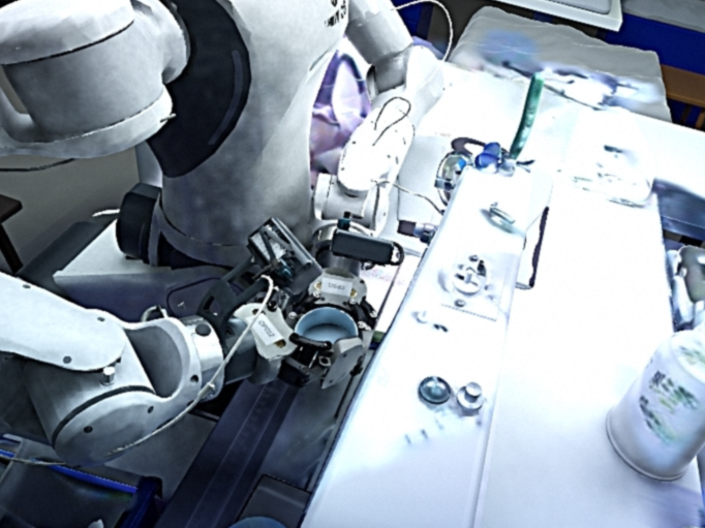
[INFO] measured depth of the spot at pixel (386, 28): 35 in.
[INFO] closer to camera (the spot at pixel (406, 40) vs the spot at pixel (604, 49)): The spot at pixel (406, 40).
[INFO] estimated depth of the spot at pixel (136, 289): 39 in.
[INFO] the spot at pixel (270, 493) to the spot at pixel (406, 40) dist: 28 in.
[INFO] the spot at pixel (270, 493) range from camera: 23 in.
